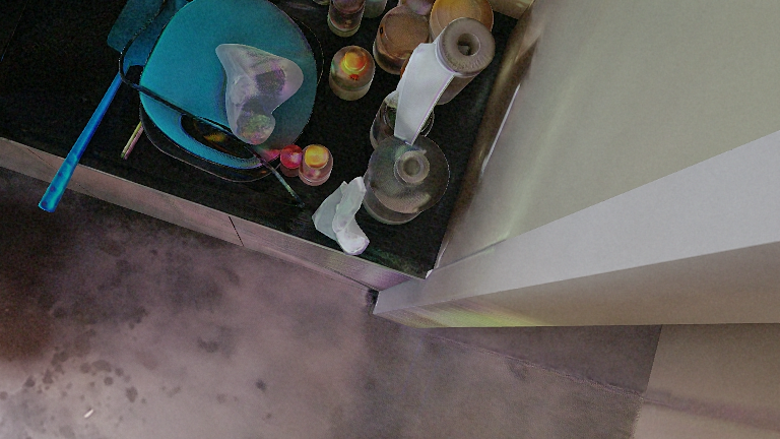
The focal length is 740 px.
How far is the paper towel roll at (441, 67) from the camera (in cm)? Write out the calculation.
Physical size ~ 22.0 cm
Opposite edges: (396, 115), (483, 23)
Apparent size = sqrt((483 - 396)**2 + (115 - 23)**2) = 127 px
Distance from the camera = focal length * physical size / apparent size = 740 * 22.0 / 127 = 128.2 cm
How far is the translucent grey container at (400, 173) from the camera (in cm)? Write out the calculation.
Physical size ~ 14.9 cm
Opposite edges: (367, 173), (448, 173)
Apparent size = 448 - 367 = 81 px
Distance from the camera = focal length * physical size / apparent size = 740 * 14.9 / 81 = 136.1 cm
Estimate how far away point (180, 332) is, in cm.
220.0
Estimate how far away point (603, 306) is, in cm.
80.8
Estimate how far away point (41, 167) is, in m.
1.86
